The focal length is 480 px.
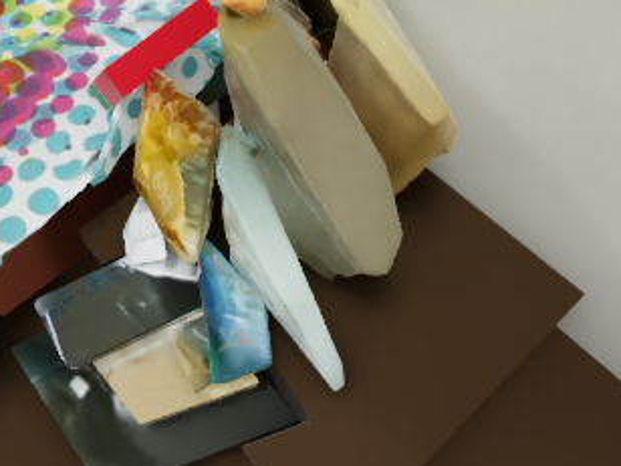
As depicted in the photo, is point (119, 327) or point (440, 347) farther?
point (440, 347)

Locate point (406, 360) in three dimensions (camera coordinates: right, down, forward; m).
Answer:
(0.069, 0.100, 0.415)

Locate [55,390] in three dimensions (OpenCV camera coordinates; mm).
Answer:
(-223, 140, 386)

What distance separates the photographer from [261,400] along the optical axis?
41.5 cm

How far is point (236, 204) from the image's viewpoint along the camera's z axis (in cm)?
29.4

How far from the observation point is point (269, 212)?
1.005ft

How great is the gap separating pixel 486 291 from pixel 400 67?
22.5 centimetres

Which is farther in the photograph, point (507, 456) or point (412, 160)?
point (507, 456)

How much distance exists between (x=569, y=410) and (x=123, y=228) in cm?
41.9

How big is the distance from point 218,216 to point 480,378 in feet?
0.806

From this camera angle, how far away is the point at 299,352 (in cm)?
40.2

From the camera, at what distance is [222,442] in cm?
39.7

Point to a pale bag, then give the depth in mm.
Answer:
(255,251), 305 mm

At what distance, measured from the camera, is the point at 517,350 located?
433 mm

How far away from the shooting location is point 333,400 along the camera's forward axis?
15.46 inches

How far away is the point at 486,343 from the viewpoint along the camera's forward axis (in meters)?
0.431

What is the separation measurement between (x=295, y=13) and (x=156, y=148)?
0.138 metres

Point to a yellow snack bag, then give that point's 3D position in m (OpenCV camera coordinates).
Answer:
[178,210], at (-0.100, -0.017, 0.346)
